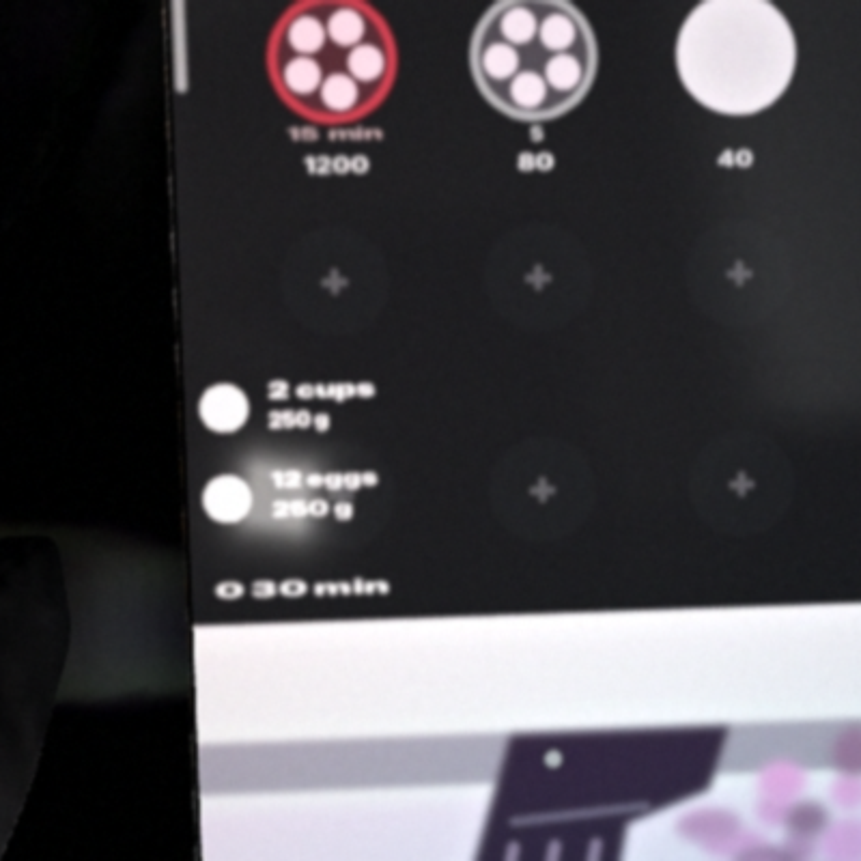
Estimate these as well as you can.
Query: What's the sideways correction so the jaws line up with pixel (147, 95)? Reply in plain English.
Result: Lining my fingers up with pixel (147, 95) takes a sideways move of 4.1 centimetres to the left.
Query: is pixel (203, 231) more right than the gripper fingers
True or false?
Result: False.
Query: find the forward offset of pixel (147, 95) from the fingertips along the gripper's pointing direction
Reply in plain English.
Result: Ignoring sideways offset, pixel (147, 95) is ahead of the fingertips along the tool axis by 3.6 centimetres.
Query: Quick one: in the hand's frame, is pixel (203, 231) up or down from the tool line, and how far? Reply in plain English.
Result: The up/down move of the end effector in its own frame that lines it up with pixel (203, 231) is 2.7 centimetres up.
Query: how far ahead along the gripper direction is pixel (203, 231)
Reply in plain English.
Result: Measured along the approach axis, the fingertips are short of pixel (203, 231) by 2.1 centimetres.
